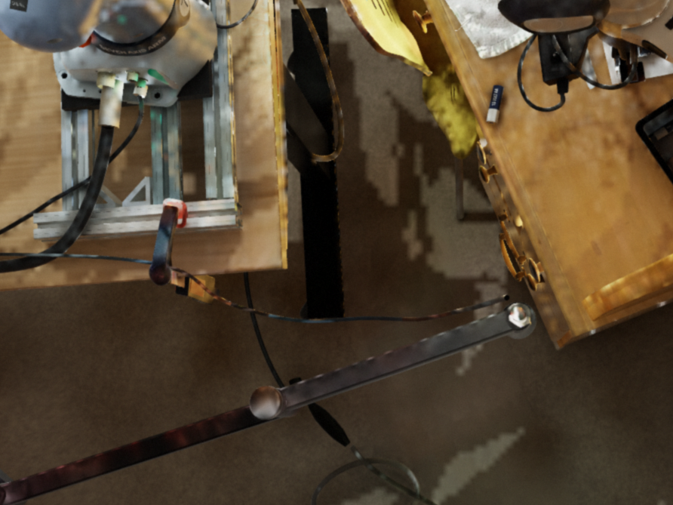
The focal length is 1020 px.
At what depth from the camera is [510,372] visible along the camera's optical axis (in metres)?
2.023

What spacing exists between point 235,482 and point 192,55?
1054mm

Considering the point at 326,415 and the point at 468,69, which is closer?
the point at 468,69

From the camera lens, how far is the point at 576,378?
2.002 meters

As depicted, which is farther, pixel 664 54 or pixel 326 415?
pixel 326 415

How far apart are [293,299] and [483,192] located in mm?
448

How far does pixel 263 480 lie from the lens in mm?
2070

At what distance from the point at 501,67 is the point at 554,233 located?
0.229 metres

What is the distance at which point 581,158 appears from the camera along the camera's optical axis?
129.1 cm

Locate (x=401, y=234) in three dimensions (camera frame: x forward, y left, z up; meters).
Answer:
(2.096, -0.133, 0.037)

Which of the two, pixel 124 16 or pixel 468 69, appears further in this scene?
pixel 468 69

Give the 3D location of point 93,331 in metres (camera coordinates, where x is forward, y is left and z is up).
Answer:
(2.170, 0.513, -0.167)

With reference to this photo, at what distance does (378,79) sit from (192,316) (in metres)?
0.632

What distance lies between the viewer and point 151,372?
2.138 metres

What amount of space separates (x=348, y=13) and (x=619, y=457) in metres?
1.093

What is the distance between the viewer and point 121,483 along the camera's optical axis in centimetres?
211.5

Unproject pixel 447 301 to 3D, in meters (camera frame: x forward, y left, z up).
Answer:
(2.062, -0.223, -0.099)

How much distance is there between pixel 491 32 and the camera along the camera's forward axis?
4.342 feet

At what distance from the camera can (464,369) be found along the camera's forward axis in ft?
6.688

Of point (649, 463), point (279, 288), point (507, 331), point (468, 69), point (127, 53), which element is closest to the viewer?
point (507, 331)

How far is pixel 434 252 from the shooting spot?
2.080m

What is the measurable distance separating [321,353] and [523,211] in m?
0.874

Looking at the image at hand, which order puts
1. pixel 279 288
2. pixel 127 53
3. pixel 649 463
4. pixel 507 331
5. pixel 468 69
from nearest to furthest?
pixel 507 331, pixel 127 53, pixel 468 69, pixel 649 463, pixel 279 288
